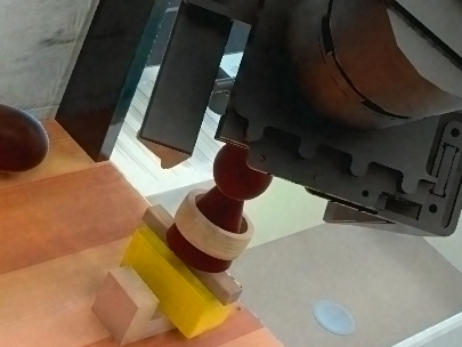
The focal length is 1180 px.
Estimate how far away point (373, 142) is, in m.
0.420
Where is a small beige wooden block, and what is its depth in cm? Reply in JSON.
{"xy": [122, 317], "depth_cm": 62.1}
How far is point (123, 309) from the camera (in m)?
0.619
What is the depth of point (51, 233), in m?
0.676
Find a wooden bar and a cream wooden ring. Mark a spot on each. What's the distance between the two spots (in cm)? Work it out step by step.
Wooden bar: at (227, 285), depth ≈ 61.3 cm
Cream wooden ring: at (194, 227), depth ≈ 60.2 cm
Gap across the image ≈ 3.5 cm
Depth gap = 61.3 − 60.2 = 1.1 cm
Total distance = √(gap across the image² + depth gap²) = √(3.5² + 1.1²) = 3.7 cm
